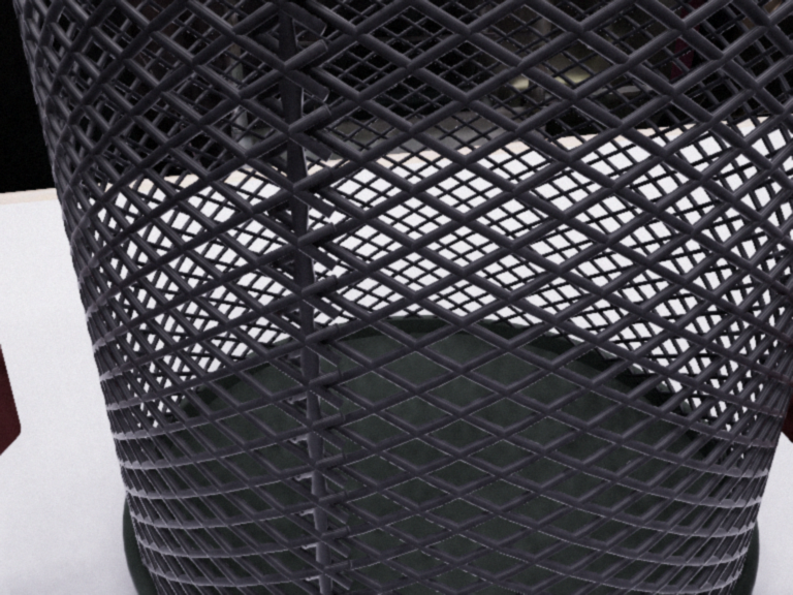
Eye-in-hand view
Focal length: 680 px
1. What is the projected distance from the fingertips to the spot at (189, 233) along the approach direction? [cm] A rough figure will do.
Still 3 cm.
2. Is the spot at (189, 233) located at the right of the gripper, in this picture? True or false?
False.
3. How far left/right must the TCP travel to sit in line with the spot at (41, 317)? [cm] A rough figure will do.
Just about 8 cm left.
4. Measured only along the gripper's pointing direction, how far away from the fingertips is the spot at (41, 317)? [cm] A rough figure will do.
About 7 cm, forward only.
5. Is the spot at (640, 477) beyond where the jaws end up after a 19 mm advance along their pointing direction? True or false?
False.
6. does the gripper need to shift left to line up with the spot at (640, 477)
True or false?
False.
